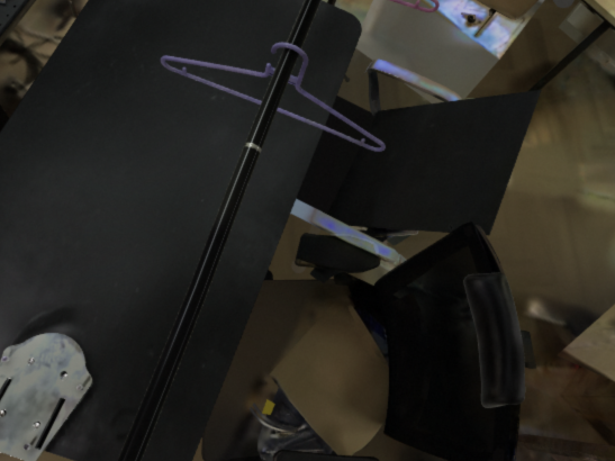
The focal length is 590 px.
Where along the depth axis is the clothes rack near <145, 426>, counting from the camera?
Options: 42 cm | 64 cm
64 cm
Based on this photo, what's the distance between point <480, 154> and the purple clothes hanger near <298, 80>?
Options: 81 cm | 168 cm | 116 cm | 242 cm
81 cm
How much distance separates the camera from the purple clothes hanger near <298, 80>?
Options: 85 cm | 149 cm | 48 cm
85 cm
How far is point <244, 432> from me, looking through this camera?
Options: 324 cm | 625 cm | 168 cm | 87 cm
168 cm
